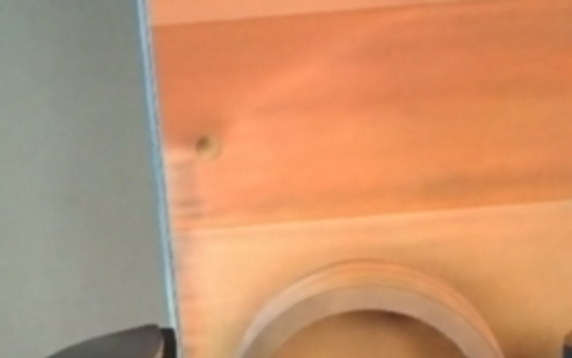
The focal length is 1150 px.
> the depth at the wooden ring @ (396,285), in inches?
6.1
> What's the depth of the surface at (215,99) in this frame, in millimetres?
167
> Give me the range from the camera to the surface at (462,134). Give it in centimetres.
16.6
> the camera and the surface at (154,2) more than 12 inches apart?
No
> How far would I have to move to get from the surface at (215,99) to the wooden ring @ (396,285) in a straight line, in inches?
1.5
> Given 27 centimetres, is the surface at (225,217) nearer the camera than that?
Yes
